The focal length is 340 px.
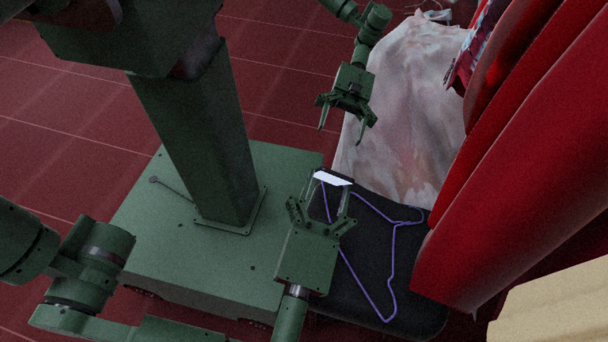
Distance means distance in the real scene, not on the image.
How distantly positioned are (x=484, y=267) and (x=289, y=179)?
72.1cm

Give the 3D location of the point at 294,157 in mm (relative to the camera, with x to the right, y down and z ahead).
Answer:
(-31, -47, 1179)

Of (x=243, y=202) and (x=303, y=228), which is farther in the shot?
(x=243, y=202)

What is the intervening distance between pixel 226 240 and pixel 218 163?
32.6 centimetres

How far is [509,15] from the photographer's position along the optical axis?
0.433 meters

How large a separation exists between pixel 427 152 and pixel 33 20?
0.854 metres

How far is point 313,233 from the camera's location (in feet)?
2.008

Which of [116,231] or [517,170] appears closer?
[517,170]

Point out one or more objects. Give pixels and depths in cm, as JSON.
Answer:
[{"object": "purple wire hanger", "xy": [400, 222], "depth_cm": 85.8}, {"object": "phone", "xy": [336, 177], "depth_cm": 62.9}]

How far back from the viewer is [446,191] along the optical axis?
53.2cm

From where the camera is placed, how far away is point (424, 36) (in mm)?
901

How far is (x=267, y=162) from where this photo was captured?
116.7 cm

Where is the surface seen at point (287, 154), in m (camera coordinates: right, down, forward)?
(-0.056, -0.056, 1.186)

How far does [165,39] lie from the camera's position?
45.8 centimetres

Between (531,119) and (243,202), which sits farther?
(243,202)

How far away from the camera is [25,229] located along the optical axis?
36.0cm

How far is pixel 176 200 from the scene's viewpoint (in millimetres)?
1084

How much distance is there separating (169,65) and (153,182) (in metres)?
0.739
